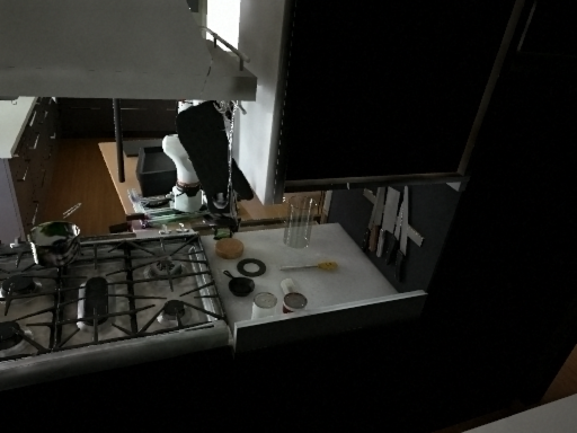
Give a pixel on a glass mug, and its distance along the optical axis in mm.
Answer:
[299,224], 1723 mm

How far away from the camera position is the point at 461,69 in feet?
3.537

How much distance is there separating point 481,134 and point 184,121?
33.35 inches

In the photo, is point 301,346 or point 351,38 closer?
point 351,38

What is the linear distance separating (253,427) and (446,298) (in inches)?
33.39

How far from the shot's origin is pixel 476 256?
1.503 metres

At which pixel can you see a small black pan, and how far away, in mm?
[247,288], 1528 mm

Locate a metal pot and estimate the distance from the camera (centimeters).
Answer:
(53, 249), 139.8 centimeters

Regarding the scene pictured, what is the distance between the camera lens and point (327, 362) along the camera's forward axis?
1.464 metres

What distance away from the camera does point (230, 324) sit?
4.489ft

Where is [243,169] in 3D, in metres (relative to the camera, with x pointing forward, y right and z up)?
(1.178, -0.124, 0.131)

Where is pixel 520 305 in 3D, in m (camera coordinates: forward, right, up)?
(1.790, 0.983, -0.375)

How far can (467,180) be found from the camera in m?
1.249

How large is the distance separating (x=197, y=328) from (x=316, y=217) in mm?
1045

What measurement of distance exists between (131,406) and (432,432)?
1.561 metres

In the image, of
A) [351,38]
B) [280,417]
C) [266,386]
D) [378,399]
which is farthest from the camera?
[378,399]

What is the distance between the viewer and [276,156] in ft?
3.223

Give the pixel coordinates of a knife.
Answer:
(369, 228)

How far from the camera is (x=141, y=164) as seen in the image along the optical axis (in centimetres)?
226.5

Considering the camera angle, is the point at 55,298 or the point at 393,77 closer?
the point at 393,77

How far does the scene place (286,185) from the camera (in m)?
1.038

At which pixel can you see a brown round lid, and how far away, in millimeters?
[237, 247], 1697 millimeters
